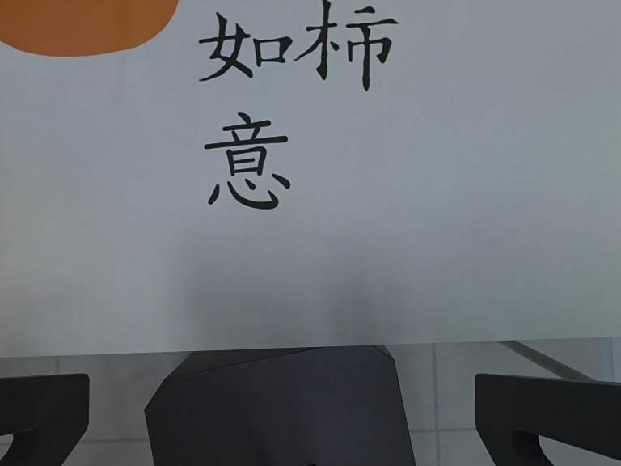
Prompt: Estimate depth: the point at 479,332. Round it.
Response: 10 inches.

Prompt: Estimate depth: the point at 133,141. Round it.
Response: 10 inches.

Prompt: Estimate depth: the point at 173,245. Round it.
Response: 10 inches.

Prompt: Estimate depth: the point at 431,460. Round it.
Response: 38 inches.

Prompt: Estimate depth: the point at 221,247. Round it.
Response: 10 inches.

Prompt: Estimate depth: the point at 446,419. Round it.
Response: 38 inches.

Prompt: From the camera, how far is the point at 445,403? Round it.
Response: 38 inches.

